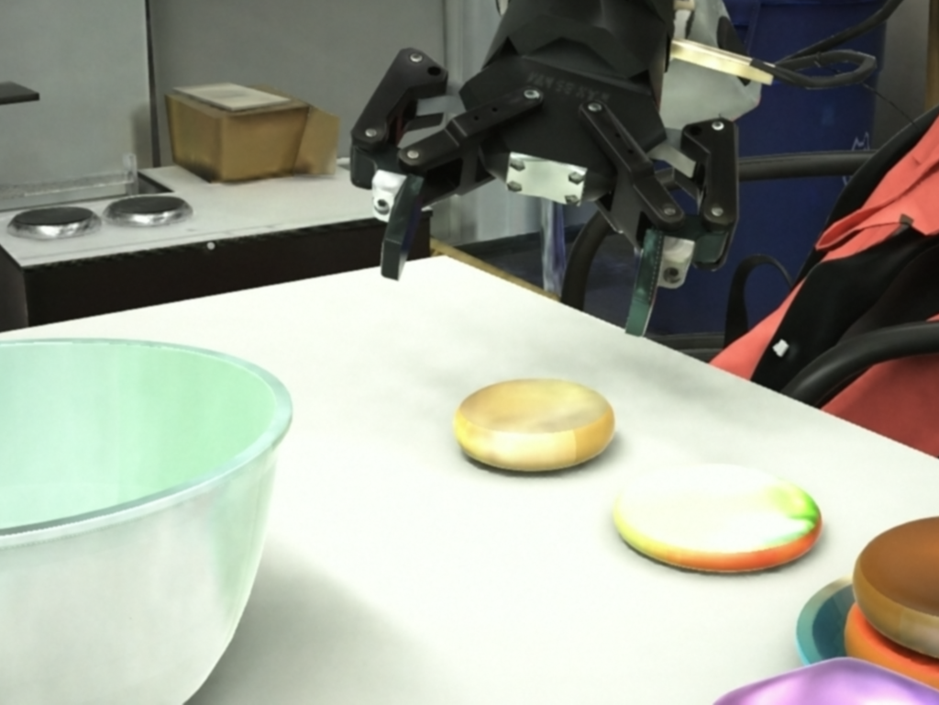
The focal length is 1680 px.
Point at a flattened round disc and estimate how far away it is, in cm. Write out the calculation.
Pixel: (704, 509)
Edge pixels: (614, 518), (821, 518)
Apparent size = 821 - 614 = 207 px
True size ≈ 6.9 cm
Depth = focal length * true size / apparent size = 1680 * 6.9 / 207 = 56.0 cm
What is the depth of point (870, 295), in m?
1.236
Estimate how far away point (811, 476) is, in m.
0.616
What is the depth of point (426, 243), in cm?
251.5
